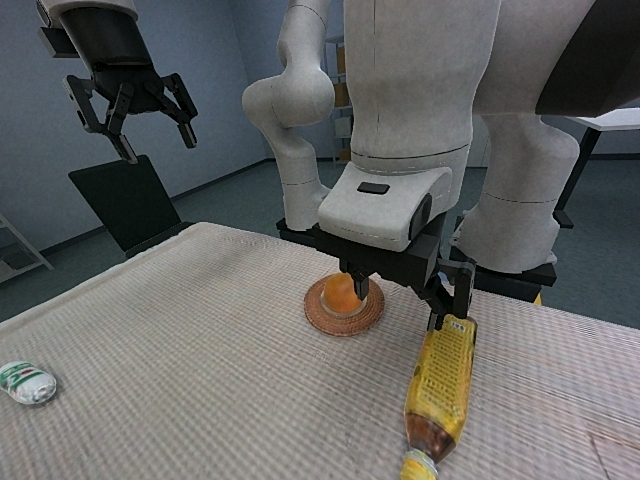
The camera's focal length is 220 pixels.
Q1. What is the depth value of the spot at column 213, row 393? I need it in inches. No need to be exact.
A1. 13 inches

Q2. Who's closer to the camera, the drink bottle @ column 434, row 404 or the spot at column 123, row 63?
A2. The drink bottle @ column 434, row 404

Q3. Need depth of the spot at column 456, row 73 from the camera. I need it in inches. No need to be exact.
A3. 5 inches

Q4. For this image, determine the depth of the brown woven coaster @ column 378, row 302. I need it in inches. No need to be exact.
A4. 17 inches

